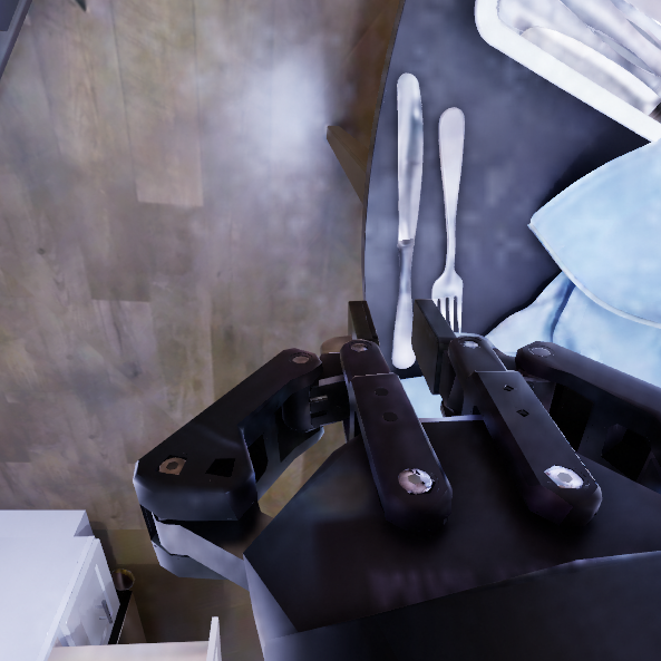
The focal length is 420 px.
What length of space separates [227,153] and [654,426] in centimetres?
99.3

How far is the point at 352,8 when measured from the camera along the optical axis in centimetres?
83.6

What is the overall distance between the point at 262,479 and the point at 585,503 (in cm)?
7.0

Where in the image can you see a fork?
(446, 129)

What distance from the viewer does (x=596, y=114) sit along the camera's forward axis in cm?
28.2

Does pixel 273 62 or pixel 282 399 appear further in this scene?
pixel 273 62

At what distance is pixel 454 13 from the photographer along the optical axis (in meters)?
0.247

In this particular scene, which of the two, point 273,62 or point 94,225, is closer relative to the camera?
point 273,62

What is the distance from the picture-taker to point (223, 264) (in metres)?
1.078

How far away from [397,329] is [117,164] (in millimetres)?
869

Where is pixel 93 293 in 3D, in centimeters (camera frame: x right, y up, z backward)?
(-61.7, 9.2, -108.7)

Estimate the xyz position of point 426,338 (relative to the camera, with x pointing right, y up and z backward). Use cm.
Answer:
(3.4, -0.3, -14.8)

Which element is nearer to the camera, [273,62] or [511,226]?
[511,226]

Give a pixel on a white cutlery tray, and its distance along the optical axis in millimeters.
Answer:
[504, 35], 215 millimeters

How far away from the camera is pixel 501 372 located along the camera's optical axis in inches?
4.03

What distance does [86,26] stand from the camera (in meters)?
0.811

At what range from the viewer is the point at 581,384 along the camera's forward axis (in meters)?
0.108

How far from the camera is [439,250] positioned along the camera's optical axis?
32.1cm

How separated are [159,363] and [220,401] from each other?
1.215 meters
